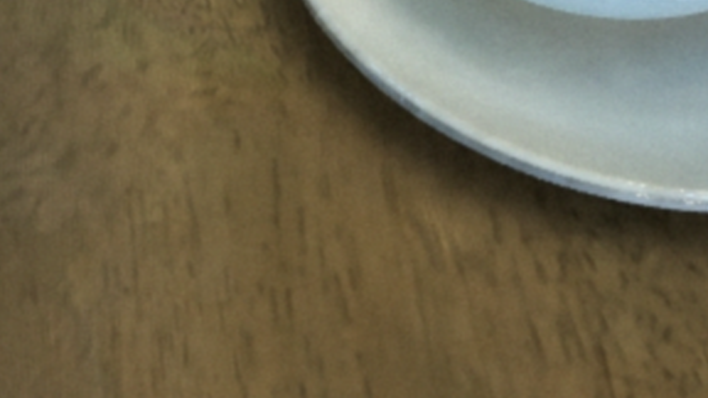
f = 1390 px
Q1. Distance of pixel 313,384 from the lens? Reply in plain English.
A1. Looking through the camera, pixel 313,384 is about 0.250 m away.

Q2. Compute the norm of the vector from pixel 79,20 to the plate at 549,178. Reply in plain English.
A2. distance from pixel 79,20 to the plate at 549,178 is roughly 0.108 m

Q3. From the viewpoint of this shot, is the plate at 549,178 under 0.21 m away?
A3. no

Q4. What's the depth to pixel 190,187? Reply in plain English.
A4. The distance from the camera to pixel 190,187 is 0.273 m.

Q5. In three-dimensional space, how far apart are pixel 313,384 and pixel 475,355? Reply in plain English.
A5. The direct distance between pixel 313,384 and pixel 475,355 works out to 0.030 m.

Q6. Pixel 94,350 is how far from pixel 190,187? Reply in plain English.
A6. Pixel 190,187 and pixel 94,350 are 0.040 m apart.

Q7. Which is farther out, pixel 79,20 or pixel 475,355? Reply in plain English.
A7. Of pixel 79,20 and pixel 475,355, the one sitting further away is pixel 79,20.

